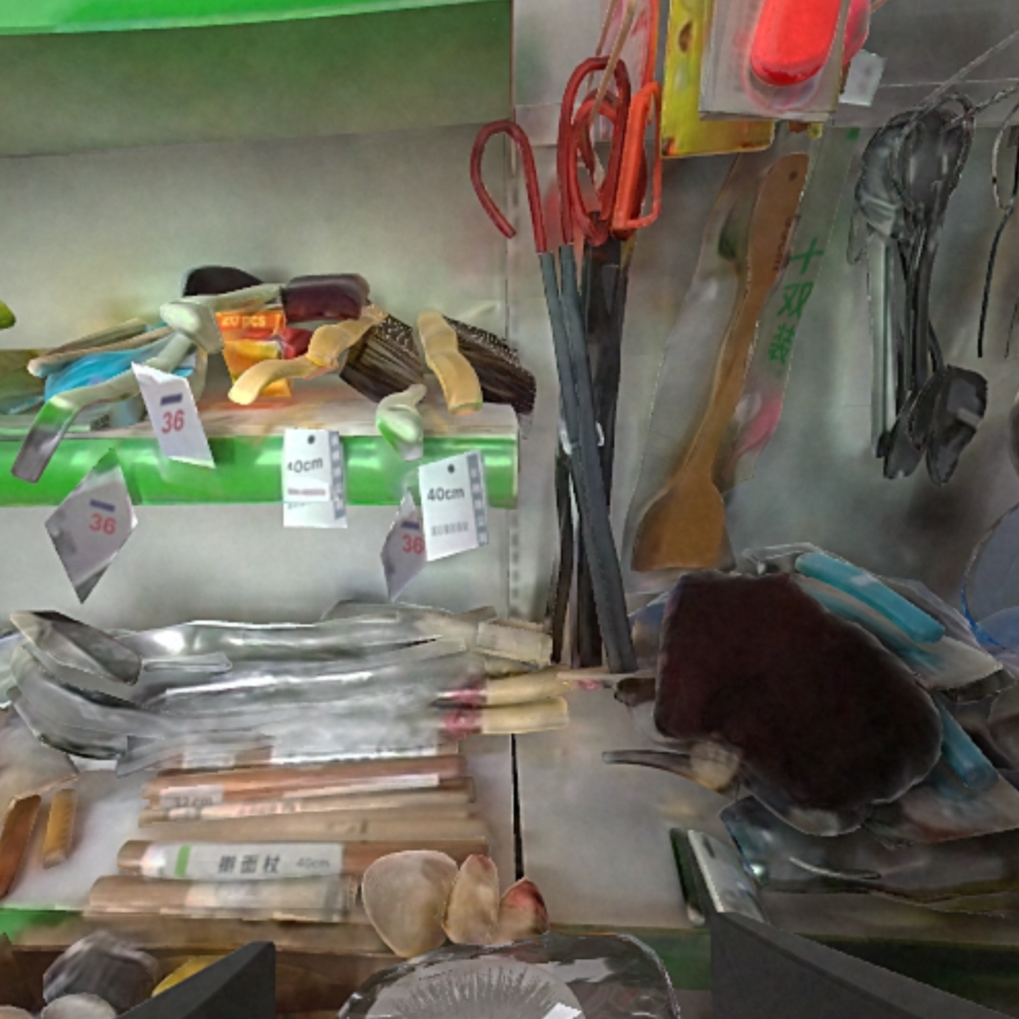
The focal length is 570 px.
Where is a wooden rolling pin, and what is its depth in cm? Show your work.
Pixel: (461, 785)
Edges: (138, 820), (476, 788)
Apparent size = sqrt((476 - 138)**2 + (820 - 788)**2) = 340 px
Actual size ~ 29.8 cm
Distance from the camera = focal length * actual size / apparent size = 570 * 29.8 / 340 = 50.0 cm
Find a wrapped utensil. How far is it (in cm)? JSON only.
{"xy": [118, 668], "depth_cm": 49.7}
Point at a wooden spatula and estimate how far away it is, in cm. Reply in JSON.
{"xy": [691, 409], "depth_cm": 54.4}
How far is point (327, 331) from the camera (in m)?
0.341
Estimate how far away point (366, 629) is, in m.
0.568
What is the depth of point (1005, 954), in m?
0.397
